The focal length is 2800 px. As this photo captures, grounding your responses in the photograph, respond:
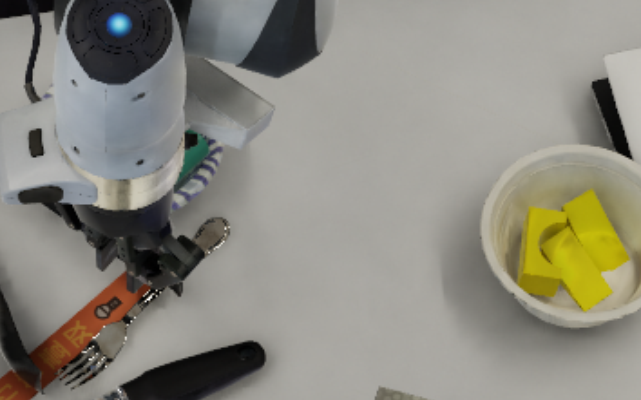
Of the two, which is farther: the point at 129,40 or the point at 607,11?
the point at 607,11

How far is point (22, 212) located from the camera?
2.191 meters

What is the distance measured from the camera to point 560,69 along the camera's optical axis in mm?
2281

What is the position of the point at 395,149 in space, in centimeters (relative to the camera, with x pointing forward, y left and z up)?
(223.6, -6.0, 4.1)

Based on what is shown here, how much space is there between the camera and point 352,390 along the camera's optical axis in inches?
83.86

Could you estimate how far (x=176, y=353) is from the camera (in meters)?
2.138

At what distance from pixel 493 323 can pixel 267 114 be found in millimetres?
309

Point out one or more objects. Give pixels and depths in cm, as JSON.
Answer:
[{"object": "white bowl", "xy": [554, 172], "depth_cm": 218.4}, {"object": "black handled utensil", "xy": [230, 364], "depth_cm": 211.1}, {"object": "small metal utensil", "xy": [104, 339], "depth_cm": 213.5}]

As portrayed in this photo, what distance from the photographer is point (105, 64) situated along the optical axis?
5.816 feet

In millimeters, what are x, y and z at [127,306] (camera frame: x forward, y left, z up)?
(2151, 149, -82)

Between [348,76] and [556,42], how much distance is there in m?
0.175

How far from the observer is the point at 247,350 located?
212.8cm

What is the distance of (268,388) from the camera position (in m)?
2.127

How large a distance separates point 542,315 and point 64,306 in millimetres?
368

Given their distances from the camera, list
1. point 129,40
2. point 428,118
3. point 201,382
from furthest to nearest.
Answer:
point 428,118 → point 201,382 → point 129,40

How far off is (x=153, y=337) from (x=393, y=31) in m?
0.342

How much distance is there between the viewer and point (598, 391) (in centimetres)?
214.0
